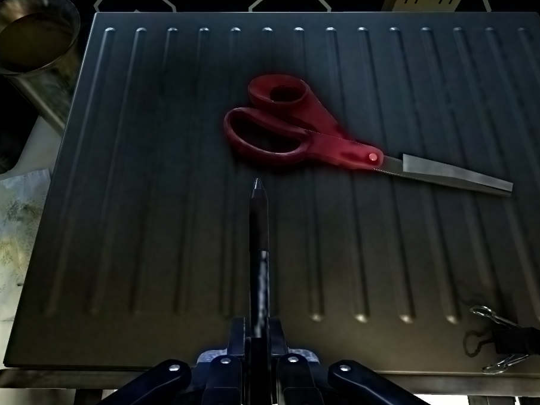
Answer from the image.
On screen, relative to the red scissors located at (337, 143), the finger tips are lower.
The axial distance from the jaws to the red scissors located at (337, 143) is 9cm.
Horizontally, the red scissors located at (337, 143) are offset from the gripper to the right.
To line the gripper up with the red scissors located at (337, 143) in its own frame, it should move 6cm to the right and 10cm up.
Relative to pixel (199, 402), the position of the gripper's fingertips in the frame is higher.
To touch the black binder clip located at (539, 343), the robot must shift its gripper 15cm to the right, 1cm down and 1cm forward.
